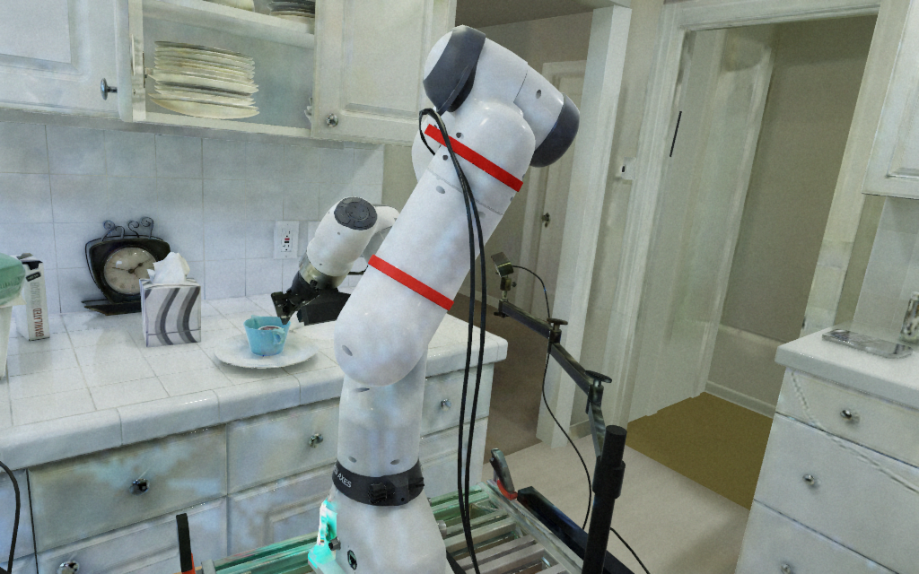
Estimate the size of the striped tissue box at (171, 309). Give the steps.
True size ≈ 13.7 cm
Endpoints: (169, 283), (174, 345)
Size in pixels = sqrt((174 - 169)^2 + (345 - 283)^2) = 62 px
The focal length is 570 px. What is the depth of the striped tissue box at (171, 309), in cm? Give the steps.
Distance from the camera = focal length * true size / size in pixels = 570 * 13.7 / 62 = 126.0 cm
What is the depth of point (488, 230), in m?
0.680
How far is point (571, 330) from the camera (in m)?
2.687
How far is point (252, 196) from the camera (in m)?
1.609
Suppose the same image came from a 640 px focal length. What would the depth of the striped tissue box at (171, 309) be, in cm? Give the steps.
Distance from the camera = focal length * true size / size in pixels = 640 * 13.7 / 62 = 141.4 cm
